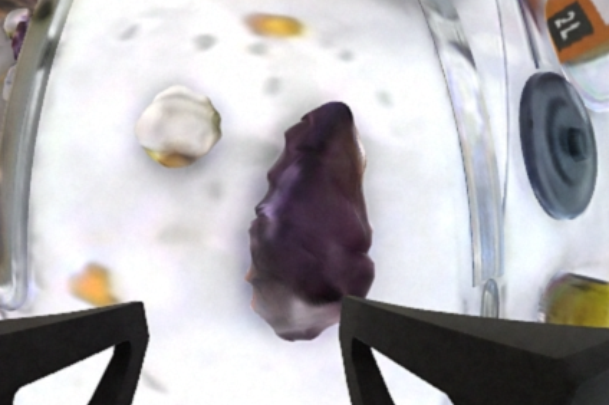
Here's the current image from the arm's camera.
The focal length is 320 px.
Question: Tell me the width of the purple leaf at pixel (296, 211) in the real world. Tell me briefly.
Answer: Probably around 0.063 m.

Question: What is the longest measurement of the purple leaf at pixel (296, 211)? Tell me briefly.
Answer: 0.116 m, roughly.

